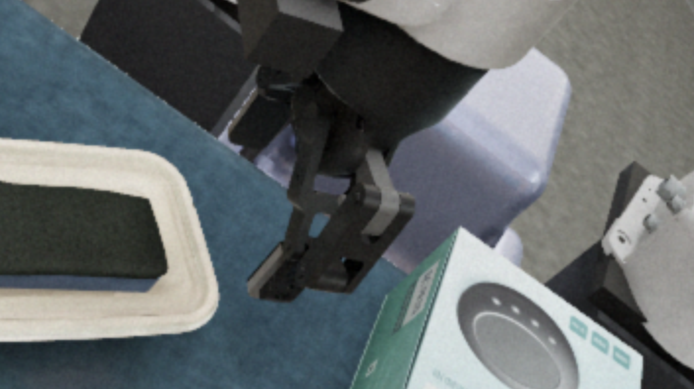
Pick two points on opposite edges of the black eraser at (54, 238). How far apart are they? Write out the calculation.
Real span ≈ 5.6 cm
Opposite edges: (52, 288), (57, 186)
Span in the image = √((57 - 52)² + (288 - 186)²) = 102 px
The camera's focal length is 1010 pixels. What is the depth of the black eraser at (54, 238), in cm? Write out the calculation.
Distance = focal length · real span / span in the image = 1010 · 5.6 / 102 = 55.5 cm
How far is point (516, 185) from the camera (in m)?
0.894
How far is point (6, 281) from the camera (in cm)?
50.4
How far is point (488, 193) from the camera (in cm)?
90.5
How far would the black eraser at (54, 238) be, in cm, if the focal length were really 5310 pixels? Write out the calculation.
Distance = focal length · real span / span in the image = 5310 · 5.6 / 102 = 291.5 cm
